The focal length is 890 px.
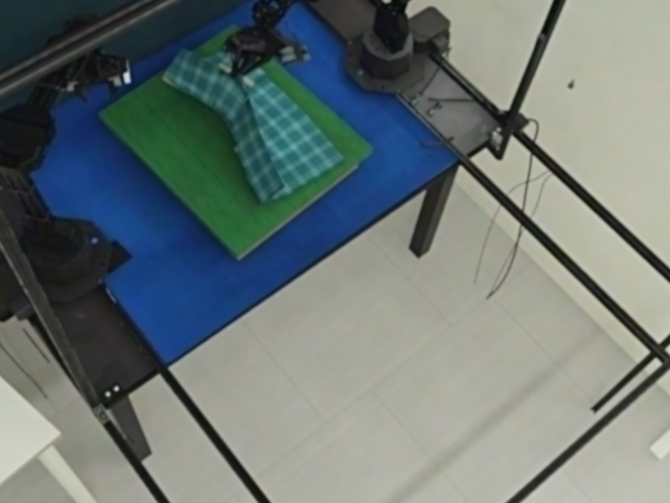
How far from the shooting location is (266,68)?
84.23 inches

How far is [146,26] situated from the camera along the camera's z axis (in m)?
2.173

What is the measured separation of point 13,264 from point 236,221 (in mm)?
781

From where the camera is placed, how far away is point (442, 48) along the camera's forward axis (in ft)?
7.339

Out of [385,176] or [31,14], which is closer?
[31,14]

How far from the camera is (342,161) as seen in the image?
202.5 cm

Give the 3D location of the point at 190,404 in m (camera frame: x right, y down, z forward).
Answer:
(-0.298, 0.312, 1.816)

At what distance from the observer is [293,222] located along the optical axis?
6.714 feet

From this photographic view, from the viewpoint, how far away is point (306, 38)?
230.1 centimetres

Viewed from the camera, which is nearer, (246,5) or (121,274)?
(121,274)

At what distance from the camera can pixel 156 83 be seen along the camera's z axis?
6.877 ft

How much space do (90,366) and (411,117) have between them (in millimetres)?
966

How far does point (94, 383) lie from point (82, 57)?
26.18 inches

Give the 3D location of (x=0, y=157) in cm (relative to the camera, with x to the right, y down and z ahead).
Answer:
(-59.1, -16.6, 154.8)

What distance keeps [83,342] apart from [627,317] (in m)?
1.183

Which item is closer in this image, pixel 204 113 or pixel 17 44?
pixel 17 44

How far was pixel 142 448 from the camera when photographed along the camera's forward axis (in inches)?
94.65
